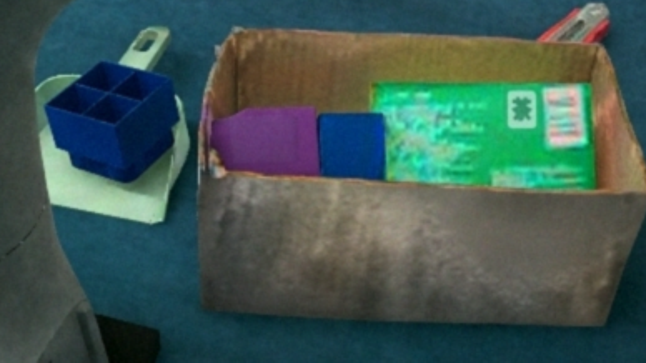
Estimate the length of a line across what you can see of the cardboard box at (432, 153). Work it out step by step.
Actual size ≈ 18.9 cm
Endpoints: (426, 321), (437, 35)
Size in pixels = √((437 - 426)² + (321 - 35)²) = 286 px
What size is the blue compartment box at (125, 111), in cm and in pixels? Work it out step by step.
Actual size ≈ 9.0 cm
Endpoints: (70, 159), (166, 76)
Size in pixels = √((166 - 70)² + (159 - 76)²) = 127 px
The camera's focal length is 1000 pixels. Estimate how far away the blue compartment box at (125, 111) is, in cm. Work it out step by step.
Distance = focal length · actual size / size in pixels = 1000 · 9.0 / 127 = 70.9 cm
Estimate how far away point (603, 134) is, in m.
0.647
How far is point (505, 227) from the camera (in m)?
0.579
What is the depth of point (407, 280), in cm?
60.5
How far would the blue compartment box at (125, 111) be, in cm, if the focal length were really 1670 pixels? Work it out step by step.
Distance = focal length · actual size / size in pixels = 1670 · 9.0 / 127 = 118.3 cm
